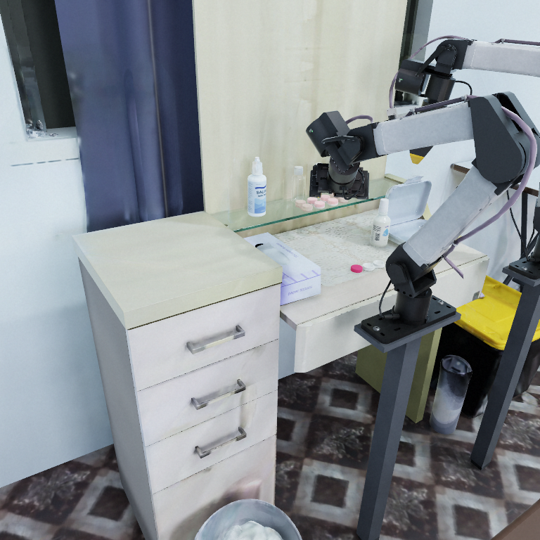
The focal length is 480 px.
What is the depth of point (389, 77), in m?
1.32
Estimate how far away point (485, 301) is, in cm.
168.5
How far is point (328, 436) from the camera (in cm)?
156.6
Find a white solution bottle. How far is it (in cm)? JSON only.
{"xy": [381, 240], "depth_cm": 124.2}
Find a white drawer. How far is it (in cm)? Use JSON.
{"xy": [246, 325], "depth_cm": 94.2}
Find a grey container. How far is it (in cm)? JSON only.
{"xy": [444, 407], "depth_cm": 153.1}
